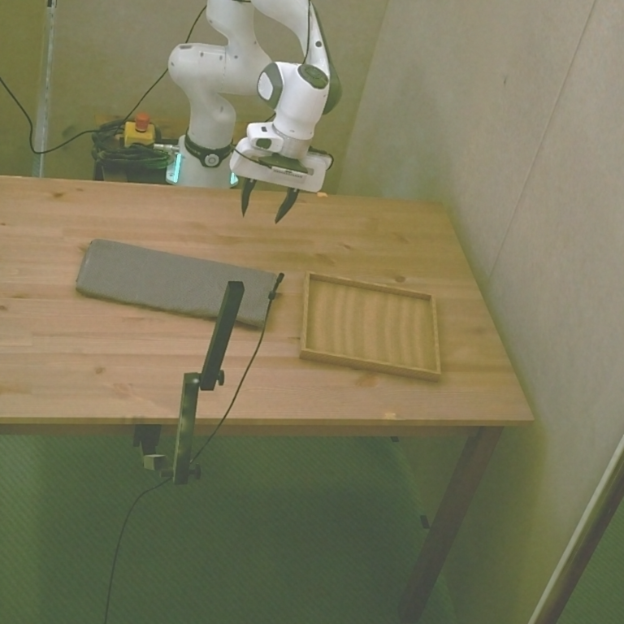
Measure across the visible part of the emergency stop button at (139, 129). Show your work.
Real size ≈ 7.5 cm
Edge pixels: (125, 127), (154, 132)
Apparent size = √((154 - 125)² + (132 - 127)²) = 29 px
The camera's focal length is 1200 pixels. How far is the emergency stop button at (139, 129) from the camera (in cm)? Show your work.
Depth = focal length · real size / apparent size = 1200 · 7.5 / 29 = 310.3 cm
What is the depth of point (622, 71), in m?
2.24
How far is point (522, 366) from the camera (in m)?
2.61
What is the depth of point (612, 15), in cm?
229.2
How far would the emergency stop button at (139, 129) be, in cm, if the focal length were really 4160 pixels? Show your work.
Depth = focal length · real size / apparent size = 4160 · 7.5 / 29 = 1075.9 cm
